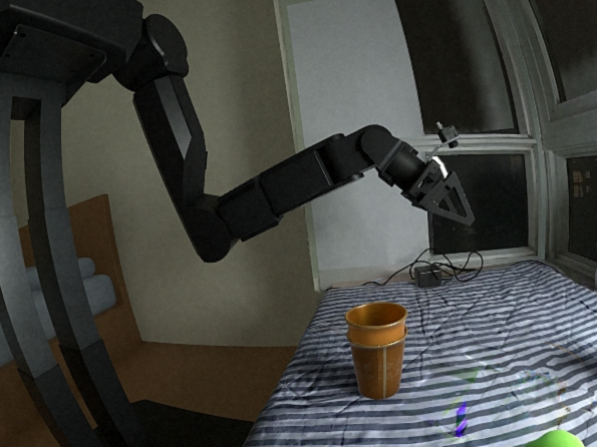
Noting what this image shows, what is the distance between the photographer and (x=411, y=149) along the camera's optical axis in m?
0.403

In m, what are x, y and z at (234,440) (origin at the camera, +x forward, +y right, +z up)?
(0.520, -0.152, -0.494)

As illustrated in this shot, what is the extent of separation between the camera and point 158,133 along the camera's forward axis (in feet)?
1.417

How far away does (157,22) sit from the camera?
14.86 inches

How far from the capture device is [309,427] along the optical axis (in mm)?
258

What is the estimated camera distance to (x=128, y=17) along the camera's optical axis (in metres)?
0.314

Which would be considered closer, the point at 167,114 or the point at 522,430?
the point at 522,430

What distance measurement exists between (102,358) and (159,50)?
1.647 feet

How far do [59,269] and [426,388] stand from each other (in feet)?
1.716

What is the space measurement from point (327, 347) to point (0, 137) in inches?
23.27

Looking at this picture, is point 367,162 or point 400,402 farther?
point 367,162

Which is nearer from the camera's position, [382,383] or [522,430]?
[522,430]

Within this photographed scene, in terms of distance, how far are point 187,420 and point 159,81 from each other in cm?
77.5

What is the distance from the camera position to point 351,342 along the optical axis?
0.291m

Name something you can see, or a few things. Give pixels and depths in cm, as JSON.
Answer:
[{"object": "black power adapter", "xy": [422, 281], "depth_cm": 62.5}, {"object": "orange-brown paper cup", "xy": [375, 361], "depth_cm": 27.7}]

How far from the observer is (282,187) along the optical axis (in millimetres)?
448

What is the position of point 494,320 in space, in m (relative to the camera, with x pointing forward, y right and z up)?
(0.404, 0.343, -0.162)

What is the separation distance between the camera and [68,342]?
324mm
